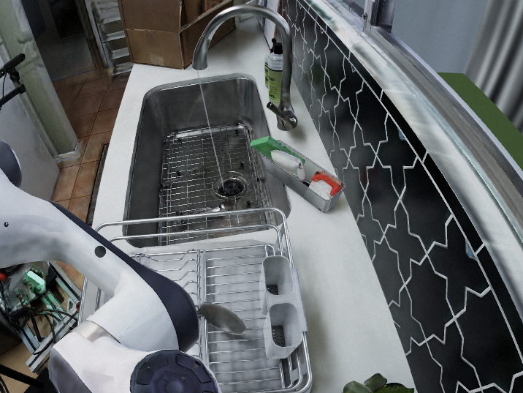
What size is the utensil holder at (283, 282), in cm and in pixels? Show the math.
Real span ~ 16.5 cm
Edges: (276, 255), (288, 355)
Span in the image = sqrt((288 - 276)**2 + (355 - 255)**2) = 101 px
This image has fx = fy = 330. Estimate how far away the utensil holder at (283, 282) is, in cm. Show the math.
Depth = focal length * real span / span in the image = 330 * 16.5 / 101 = 53.9 cm
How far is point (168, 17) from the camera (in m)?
1.039
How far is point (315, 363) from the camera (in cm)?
55.9
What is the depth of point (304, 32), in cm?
89.4
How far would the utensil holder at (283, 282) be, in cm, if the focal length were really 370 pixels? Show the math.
Depth = focal length * real span / span in the image = 370 * 16.5 / 101 = 60.4 cm
